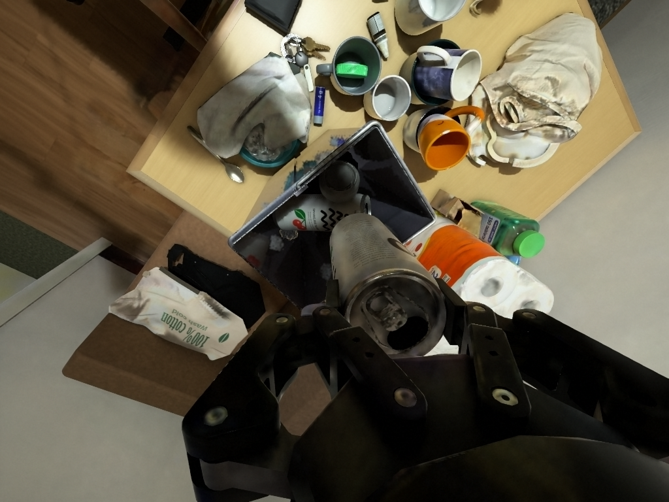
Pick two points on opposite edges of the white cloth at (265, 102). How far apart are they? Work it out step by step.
Physical span ≈ 22.3 cm
Edges: (197, 118), (309, 92)
Span in the image = √((309 − 197)² + (118 − 92)²) = 115 px
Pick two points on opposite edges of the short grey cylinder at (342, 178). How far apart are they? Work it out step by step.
Physical span ≈ 5.7 cm
Edges: (325, 196), (354, 167)
Span in the image = √((354 − 325)² + (196 − 167)²) = 41 px
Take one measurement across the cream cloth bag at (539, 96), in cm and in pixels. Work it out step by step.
Physical span ≈ 20.4 cm
Edges: (501, 64), (578, 130)
Span in the image = √((578 − 501)² + (130 − 64)²) = 101 px
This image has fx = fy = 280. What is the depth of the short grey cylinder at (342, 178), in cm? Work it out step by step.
Distance = focal length × physical span / span in the image = 280 × 5.7 / 41 = 38.9 cm
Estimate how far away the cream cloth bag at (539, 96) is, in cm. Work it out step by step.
Distance = focal length × physical span / span in the image = 280 × 20.4 / 101 = 56.6 cm
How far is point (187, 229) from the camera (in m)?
0.97
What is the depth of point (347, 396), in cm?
8.2
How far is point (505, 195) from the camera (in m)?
0.76
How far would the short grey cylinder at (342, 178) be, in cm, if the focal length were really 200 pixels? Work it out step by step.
Distance = focal length × physical span / span in the image = 200 × 5.7 / 41 = 27.8 cm
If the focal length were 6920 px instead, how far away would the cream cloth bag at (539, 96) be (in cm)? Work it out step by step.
Distance = focal length × physical span / span in the image = 6920 × 20.4 / 101 = 1397.7 cm
